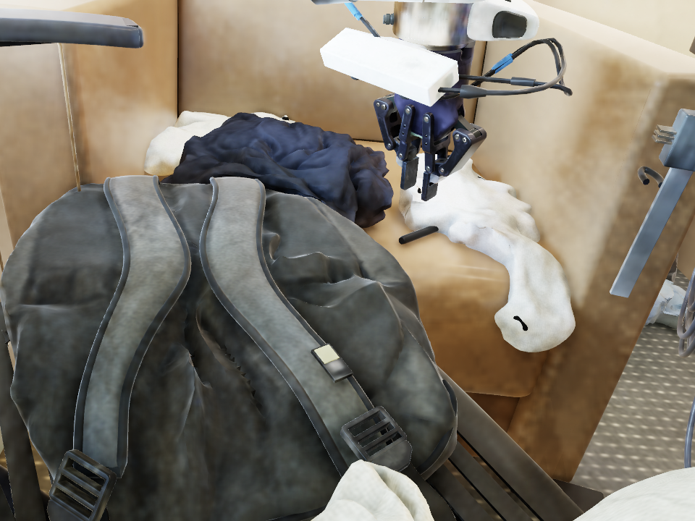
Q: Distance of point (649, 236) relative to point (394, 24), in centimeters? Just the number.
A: 29.4
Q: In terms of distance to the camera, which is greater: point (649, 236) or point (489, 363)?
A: point (489, 363)
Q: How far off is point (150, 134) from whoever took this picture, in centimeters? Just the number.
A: 84.4
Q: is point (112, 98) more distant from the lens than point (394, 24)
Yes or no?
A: Yes.
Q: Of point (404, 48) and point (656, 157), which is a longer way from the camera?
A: point (656, 157)
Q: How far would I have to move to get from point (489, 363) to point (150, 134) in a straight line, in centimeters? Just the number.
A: 58.9
